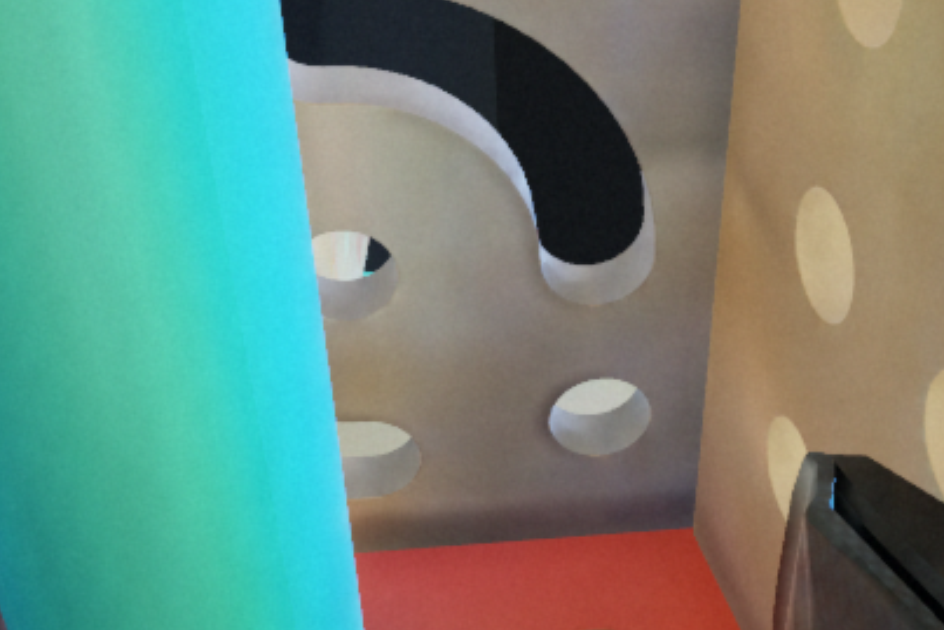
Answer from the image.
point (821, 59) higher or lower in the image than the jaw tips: higher
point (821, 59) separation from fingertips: 100 mm
